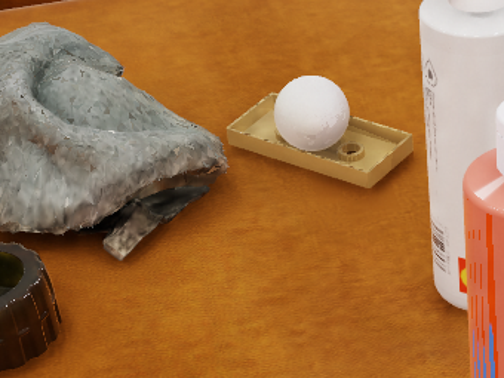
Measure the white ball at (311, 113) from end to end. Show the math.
Real size ≈ 3.7 cm
Edge pixels: (284, 86), (337, 139)
Apparent size = √((337 − 284)² + (139 − 86)²) = 75 px
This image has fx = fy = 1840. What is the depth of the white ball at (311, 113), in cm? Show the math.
Distance from the camera = focal length × real size ÷ apparent size = 1840 × 3.7 ÷ 75 = 90.8 cm
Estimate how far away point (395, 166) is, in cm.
91.9
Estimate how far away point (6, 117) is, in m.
0.845
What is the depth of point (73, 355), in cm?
80.6
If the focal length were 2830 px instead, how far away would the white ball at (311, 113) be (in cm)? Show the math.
Distance from the camera = focal length × real size ÷ apparent size = 2830 × 3.7 ÷ 75 = 139.6 cm
